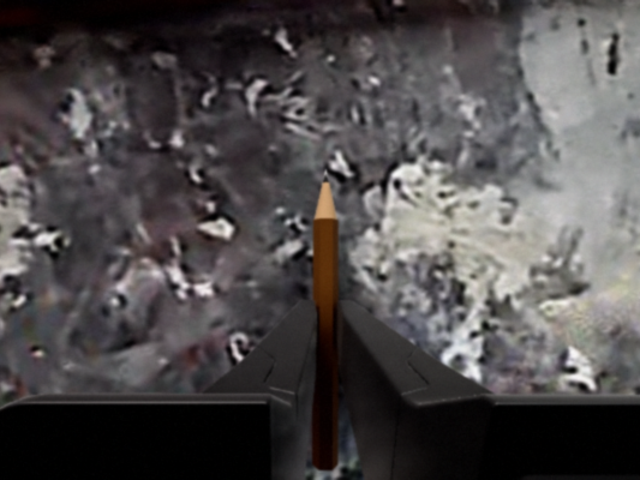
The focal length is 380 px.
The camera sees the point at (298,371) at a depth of 2.6 inches.
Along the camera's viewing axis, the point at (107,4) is 4.7 inches out.
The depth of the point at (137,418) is 1.4 inches.
